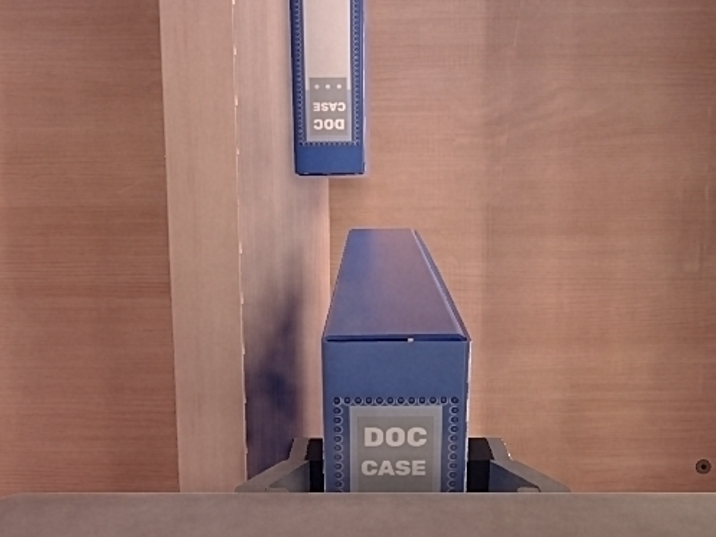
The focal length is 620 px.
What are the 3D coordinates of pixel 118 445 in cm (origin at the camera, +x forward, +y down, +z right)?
(59.7, 17.1, -23.0)

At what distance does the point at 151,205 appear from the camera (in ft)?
1.913

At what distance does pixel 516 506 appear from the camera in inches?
5.29

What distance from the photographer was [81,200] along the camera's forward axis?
0.585m

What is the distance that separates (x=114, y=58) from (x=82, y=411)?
1.080 ft

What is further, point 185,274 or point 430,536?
point 185,274

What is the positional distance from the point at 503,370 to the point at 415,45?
0.309m

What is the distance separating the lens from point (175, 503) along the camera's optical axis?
5.40 inches

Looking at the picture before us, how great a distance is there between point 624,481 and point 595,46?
406mm

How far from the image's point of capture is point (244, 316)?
0.698 ft

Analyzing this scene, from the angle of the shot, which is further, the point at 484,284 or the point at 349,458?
the point at 484,284

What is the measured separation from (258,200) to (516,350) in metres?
0.400

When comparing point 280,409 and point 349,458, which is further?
point 280,409

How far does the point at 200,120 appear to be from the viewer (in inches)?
8.15

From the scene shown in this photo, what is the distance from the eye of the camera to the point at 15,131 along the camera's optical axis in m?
0.584

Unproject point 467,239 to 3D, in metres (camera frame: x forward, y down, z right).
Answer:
(0.575, -0.026, 0.102)

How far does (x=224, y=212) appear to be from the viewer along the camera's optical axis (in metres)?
0.208
